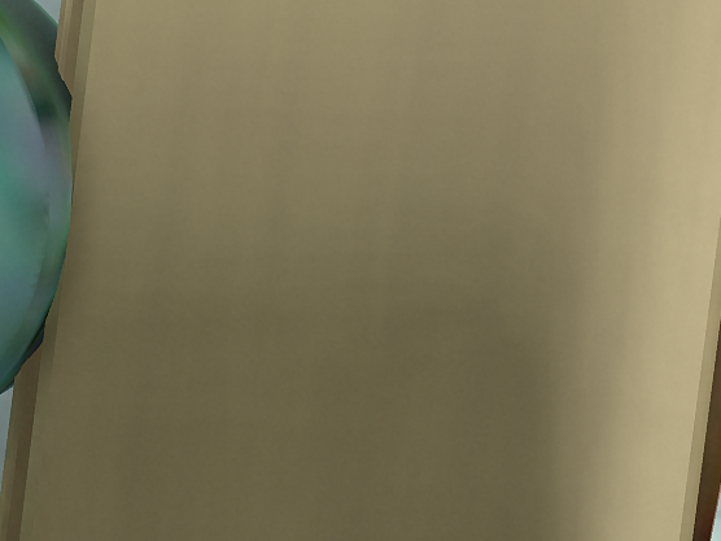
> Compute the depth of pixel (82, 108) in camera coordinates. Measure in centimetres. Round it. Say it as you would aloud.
Nine centimetres.
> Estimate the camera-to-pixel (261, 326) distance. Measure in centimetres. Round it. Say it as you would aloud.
Nine centimetres.
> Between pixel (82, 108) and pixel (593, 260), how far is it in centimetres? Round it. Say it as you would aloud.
Four centimetres.
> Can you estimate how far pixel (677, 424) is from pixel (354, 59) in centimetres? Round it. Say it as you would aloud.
Four centimetres.
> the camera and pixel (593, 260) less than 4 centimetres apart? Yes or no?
No.
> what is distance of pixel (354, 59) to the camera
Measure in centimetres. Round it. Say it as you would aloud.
Nine centimetres.
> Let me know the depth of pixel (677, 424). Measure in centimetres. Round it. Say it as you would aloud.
Nine centimetres.
